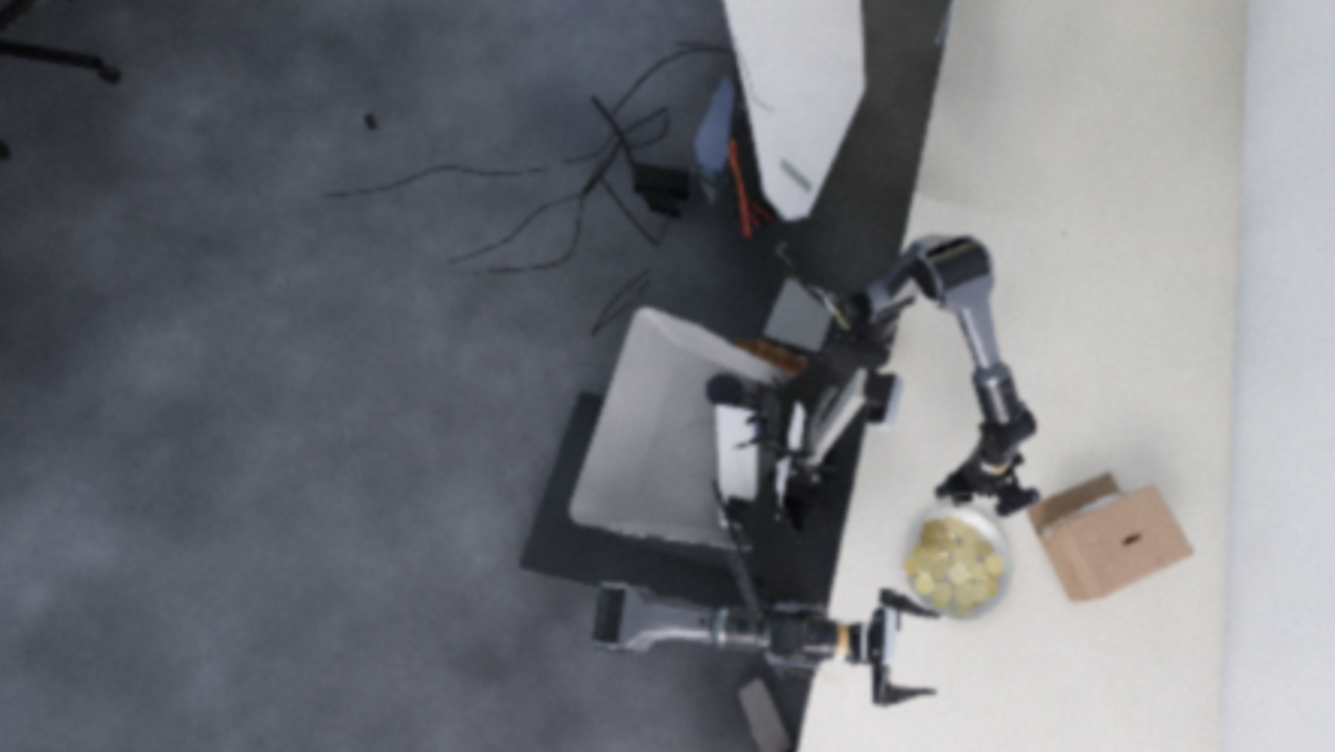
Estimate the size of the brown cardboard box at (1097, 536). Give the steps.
Real size: about 22.2 cm
Edge pixels: (1048, 561), (1165, 503)
Size in the image = sqrt((1165 - 1048)^2 + (561 - 503)^2) = 131 px
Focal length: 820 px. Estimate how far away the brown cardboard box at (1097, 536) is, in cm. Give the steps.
Distance from the camera = focal length * real size / size in the image = 820 * 22.2 / 131 = 139.0 cm
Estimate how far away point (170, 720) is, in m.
1.94
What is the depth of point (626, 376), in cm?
149.8
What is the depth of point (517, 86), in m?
2.61
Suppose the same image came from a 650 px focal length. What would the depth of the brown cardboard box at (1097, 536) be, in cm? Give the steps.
Distance from the camera = focal length * real size / size in the image = 650 * 22.2 / 131 = 110.2 cm
